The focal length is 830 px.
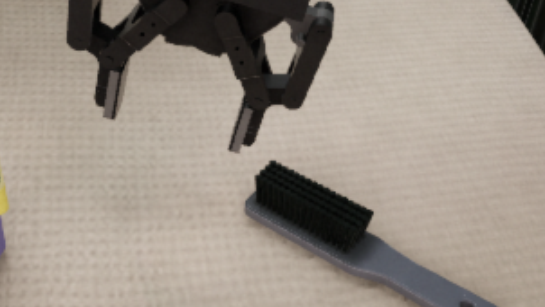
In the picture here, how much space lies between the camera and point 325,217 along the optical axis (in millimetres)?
588

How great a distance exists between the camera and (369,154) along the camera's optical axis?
0.694 meters

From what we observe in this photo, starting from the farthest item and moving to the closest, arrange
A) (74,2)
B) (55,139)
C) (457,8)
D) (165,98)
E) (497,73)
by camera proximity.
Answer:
1. (457,8)
2. (497,73)
3. (165,98)
4. (55,139)
5. (74,2)

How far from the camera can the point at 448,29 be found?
2.797 feet

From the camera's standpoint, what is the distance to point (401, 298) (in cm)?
58.1

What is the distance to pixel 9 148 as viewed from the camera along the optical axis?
662 millimetres

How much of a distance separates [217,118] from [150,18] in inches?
11.07

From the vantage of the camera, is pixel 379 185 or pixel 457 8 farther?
pixel 457 8

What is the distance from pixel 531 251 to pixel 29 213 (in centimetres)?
37.2

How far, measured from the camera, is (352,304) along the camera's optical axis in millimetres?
574

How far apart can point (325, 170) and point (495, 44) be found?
0.279m

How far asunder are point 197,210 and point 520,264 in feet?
0.804

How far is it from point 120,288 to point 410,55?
387mm

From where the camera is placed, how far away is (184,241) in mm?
605

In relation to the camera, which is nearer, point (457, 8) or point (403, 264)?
point (403, 264)

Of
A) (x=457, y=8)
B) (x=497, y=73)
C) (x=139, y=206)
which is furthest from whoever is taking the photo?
(x=457, y=8)

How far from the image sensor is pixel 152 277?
57.8 cm

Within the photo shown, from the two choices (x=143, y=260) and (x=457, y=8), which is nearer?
(x=143, y=260)

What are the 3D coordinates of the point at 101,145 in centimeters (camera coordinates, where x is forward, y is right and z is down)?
(67.4, -13.5, -0.7)

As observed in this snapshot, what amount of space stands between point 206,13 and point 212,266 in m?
0.217

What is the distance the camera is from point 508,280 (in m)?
0.601

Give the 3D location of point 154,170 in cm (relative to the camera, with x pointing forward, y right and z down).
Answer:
(65.8, -9.2, 1.3)

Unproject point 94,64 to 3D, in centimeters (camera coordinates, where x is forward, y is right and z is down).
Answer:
(75.4, -15.8, -8.0)
